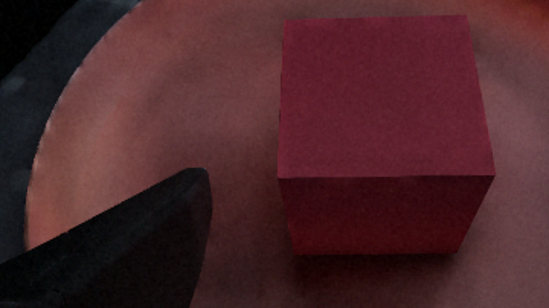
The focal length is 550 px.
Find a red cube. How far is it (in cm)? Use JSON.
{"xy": [360, 156], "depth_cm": 12.7}
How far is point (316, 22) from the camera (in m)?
0.15
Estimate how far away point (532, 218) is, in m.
0.17
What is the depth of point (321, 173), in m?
0.12
